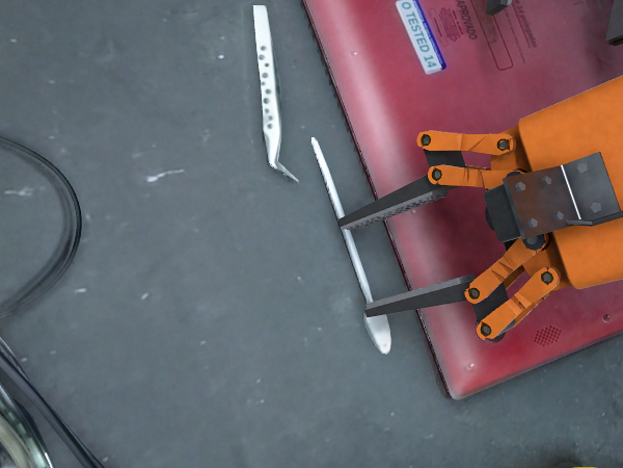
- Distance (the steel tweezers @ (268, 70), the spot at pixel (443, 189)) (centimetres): 14.1
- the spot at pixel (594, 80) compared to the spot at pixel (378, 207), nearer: spot at pixel (378, 207)
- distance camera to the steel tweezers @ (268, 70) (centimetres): 39.6
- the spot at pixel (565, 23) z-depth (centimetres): 42.4
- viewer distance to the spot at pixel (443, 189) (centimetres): 33.8
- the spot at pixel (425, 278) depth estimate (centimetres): 38.3
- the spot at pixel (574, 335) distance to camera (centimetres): 39.0
